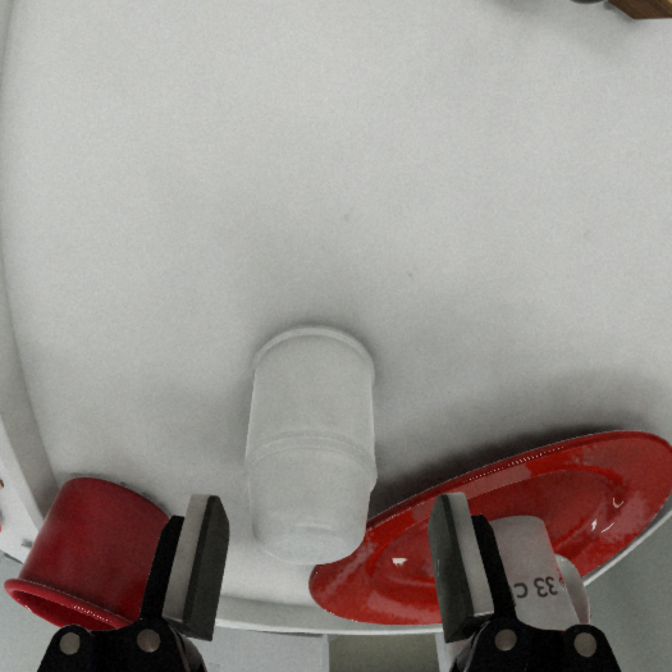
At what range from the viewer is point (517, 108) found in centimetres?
10.1

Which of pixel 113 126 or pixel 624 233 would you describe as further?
pixel 624 233

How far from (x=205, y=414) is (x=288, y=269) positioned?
0.252 ft

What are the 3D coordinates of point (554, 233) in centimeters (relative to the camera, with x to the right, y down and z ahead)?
(7.5, -3.4, 12.5)

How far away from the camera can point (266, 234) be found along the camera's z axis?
124mm

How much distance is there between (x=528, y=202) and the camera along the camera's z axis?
0.12 meters

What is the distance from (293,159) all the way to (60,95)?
0.08 meters

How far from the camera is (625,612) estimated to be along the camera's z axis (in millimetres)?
1183

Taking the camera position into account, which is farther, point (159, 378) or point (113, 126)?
point (159, 378)

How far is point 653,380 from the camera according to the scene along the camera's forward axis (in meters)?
0.17

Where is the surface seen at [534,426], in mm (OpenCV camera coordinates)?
(95, 45, 180)

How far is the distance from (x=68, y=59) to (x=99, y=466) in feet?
0.64

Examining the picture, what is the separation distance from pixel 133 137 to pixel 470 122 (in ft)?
0.33

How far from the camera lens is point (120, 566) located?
164 mm

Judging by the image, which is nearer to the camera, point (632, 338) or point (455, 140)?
point (455, 140)

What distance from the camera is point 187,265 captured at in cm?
12.9

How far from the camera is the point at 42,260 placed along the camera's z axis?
0.411 feet
